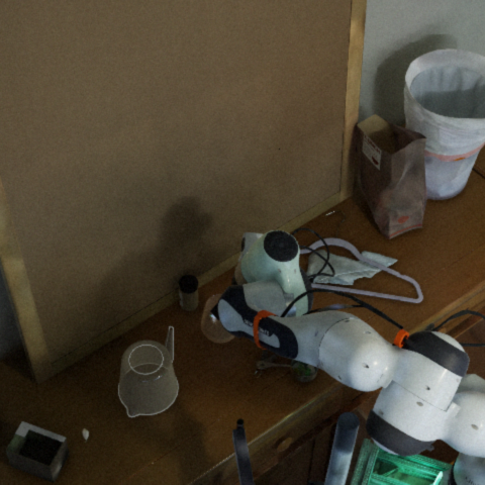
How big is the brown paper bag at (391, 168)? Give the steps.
True span ~ 27.4 cm
Edges: (391, 123), (393, 237)
Apparent span = sqrt((393 - 391)**2 + (237 - 123)**2) = 114 px
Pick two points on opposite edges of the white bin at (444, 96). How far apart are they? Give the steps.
True span ~ 36.5 cm
Edges: (456, 48), (456, 195)
Apparent span = 195 - 48 = 147 px
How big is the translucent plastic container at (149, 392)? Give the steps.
True span ~ 16.6 cm
Edges: (144, 340), (150, 415)
Apparent span = sqrt((150 - 144)**2 + (415 - 340)**2) = 75 px
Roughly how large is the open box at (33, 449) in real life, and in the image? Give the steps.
True span ~ 12.3 cm
Edges: (11, 441), (65, 462)
Apparent span = sqrt((65 - 11)**2 + (462 - 441)**2) = 58 px
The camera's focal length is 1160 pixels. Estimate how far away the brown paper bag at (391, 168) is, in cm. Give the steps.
Distance = focal length * true span / apparent span = 1160 * 27.4 / 114 = 278.8 cm
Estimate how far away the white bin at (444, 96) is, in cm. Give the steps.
Distance = focal length * true span / apparent span = 1160 * 36.5 / 147 = 288.0 cm
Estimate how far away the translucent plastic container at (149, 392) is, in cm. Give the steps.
Distance = focal length * true span / apparent span = 1160 * 16.6 / 75 = 256.7 cm
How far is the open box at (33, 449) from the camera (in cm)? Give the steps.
Distance = focal length * true span / apparent span = 1160 * 12.3 / 58 = 246.0 cm
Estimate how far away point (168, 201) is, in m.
2.410
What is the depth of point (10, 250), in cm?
218.4
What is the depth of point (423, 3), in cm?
272.3
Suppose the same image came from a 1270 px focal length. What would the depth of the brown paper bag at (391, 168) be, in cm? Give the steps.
Distance = focal length * true span / apparent span = 1270 * 27.4 / 114 = 305.2 cm
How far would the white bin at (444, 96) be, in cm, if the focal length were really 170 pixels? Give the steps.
Distance = focal length * true span / apparent span = 170 * 36.5 / 147 = 42.2 cm
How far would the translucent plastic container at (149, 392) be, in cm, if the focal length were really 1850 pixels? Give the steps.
Distance = focal length * true span / apparent span = 1850 * 16.6 / 75 = 409.5 cm
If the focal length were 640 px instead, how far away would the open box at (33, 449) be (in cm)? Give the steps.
Distance = focal length * true span / apparent span = 640 * 12.3 / 58 = 135.7 cm
